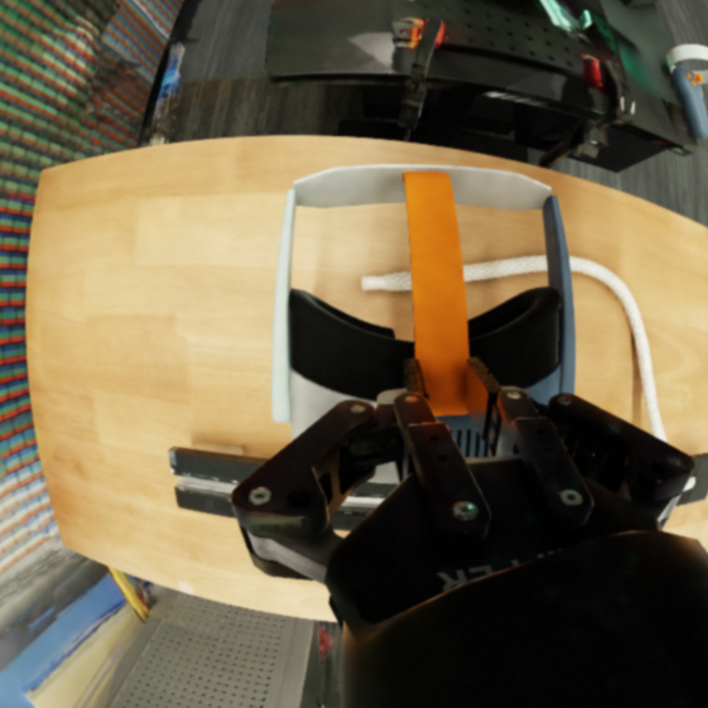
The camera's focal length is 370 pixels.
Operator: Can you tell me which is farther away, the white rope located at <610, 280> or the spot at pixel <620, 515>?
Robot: white rope located at <610, 280>
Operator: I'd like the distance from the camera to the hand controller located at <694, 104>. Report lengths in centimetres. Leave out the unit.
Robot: 26.2
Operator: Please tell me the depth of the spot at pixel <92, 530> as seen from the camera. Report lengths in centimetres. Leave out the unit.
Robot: 42.1
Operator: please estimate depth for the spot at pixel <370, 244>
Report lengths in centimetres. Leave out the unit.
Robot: 34.7
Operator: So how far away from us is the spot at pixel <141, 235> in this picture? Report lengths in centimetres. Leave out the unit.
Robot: 35.6
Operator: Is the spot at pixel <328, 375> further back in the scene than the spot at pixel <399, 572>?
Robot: Yes
